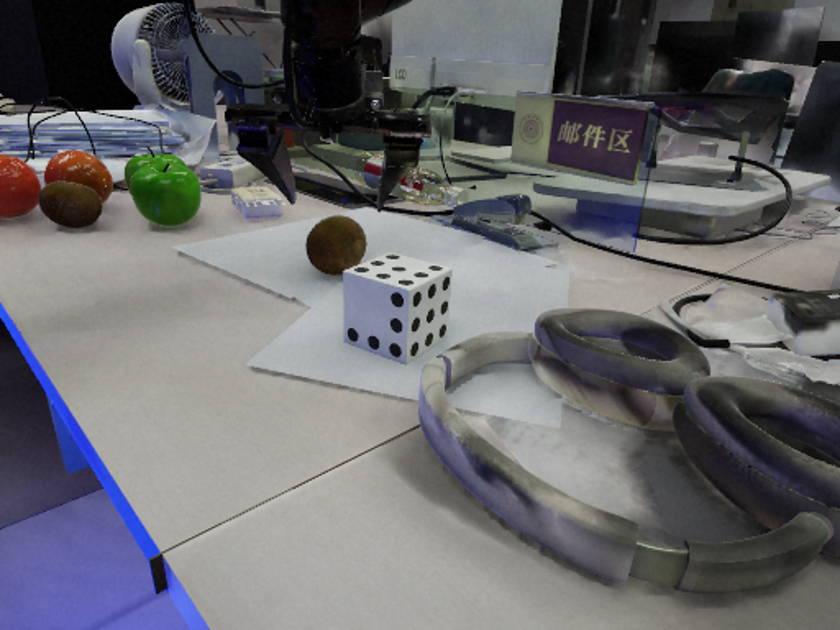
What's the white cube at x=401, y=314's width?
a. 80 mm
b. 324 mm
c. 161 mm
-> a
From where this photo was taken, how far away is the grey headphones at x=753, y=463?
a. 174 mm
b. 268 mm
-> b
